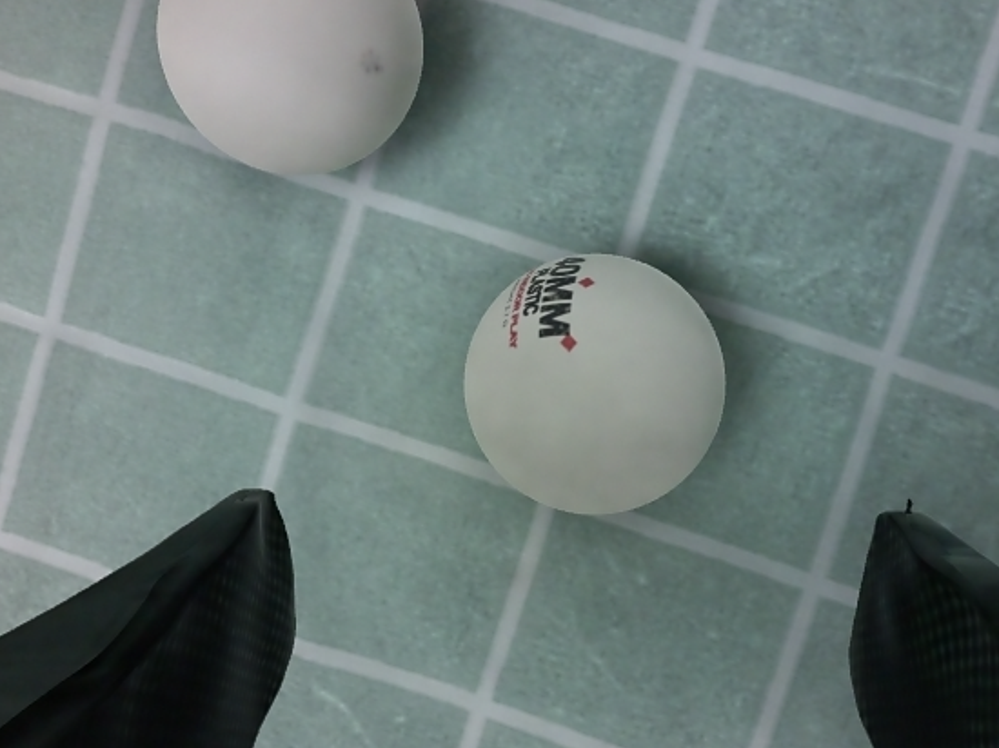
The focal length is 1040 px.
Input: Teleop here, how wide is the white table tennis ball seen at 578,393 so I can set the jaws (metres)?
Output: 0.038 m
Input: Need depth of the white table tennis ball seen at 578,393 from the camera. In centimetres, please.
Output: 14.1 cm
